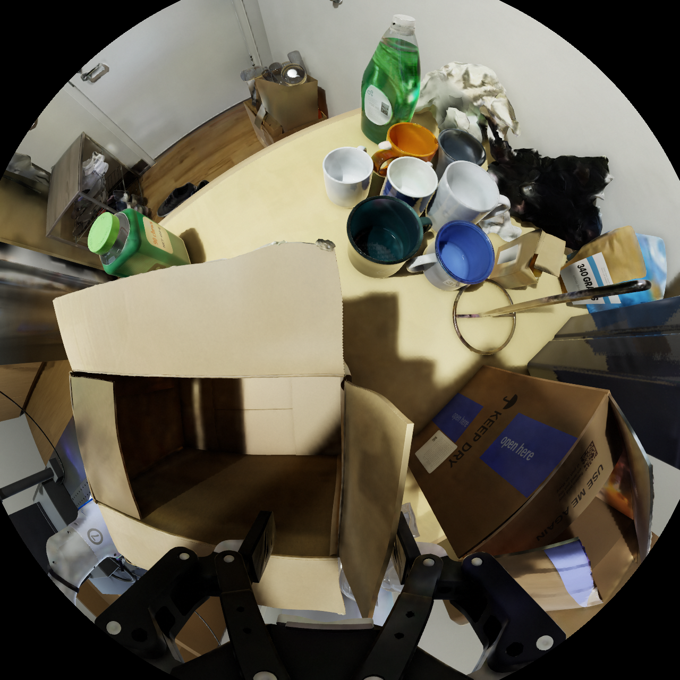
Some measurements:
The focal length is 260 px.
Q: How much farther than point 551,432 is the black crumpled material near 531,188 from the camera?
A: 176 millimetres
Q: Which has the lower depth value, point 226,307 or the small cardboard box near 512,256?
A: point 226,307
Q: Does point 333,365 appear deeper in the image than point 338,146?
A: no
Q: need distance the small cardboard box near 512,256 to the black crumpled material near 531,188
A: 186 millimetres
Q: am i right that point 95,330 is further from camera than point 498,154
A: no
